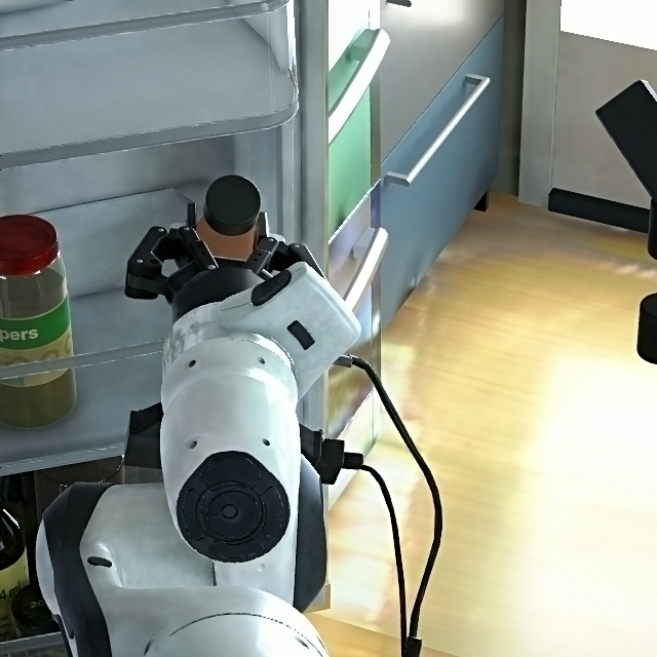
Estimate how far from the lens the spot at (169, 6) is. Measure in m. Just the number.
1.9
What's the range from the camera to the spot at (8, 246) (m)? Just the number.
1.9
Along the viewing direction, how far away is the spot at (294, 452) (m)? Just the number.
1.5
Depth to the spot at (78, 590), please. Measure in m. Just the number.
1.5
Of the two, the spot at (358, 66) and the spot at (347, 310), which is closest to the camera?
spot at (347, 310)
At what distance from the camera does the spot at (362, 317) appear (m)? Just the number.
3.6
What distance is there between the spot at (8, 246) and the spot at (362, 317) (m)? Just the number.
1.8
